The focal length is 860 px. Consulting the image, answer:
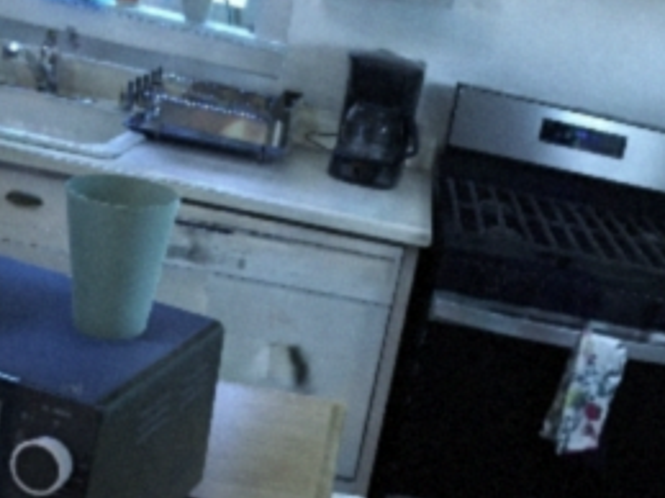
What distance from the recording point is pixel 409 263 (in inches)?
79.69

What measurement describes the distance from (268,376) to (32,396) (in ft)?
4.766

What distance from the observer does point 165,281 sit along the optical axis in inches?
82.70

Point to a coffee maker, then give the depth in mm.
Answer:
[386,75], 2189 mm

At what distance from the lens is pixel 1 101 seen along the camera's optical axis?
245.9 cm

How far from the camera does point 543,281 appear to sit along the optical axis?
1927 mm

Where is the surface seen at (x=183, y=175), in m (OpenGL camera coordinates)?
(-0.317, 0.163, -2.038)

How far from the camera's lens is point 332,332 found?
209.5 centimetres

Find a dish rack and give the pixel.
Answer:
[201,119]

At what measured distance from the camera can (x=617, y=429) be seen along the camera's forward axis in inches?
79.31

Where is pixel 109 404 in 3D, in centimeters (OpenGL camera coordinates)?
(-16.6, -12.1, -71.1)

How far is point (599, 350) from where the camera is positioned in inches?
74.10

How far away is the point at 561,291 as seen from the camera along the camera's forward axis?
6.321 feet

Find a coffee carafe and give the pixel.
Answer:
[360, 137]
